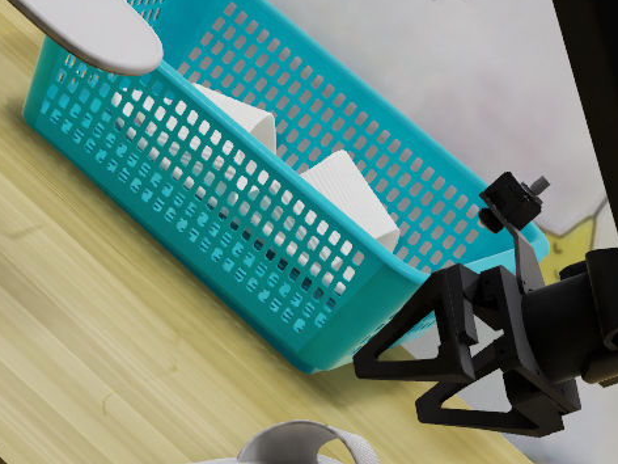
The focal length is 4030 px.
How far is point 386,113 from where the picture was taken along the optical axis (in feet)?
9.15

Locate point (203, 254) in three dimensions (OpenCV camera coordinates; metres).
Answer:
(-0.069, 0.015, 2.624)

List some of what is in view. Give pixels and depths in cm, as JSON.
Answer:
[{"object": "blue plastic basket", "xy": [316, 346], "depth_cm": 260.0}]

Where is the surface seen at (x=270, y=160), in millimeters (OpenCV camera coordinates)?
(-25, -45, 2566)

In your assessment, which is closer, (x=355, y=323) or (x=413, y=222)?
(x=355, y=323)

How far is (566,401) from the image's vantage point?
2391 mm

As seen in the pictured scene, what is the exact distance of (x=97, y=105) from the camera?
2764 millimetres

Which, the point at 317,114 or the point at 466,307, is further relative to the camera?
the point at 317,114

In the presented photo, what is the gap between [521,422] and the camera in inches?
95.38

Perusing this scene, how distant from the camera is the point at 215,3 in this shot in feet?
9.28

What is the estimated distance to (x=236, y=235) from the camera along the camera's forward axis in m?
2.61

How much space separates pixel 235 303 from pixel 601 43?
2.327ft

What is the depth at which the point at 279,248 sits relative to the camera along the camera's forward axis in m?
2.59

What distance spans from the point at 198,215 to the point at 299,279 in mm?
82

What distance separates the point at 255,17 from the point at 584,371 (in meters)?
0.56

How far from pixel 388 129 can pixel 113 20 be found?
0.40m

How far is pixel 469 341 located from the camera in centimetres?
233.5
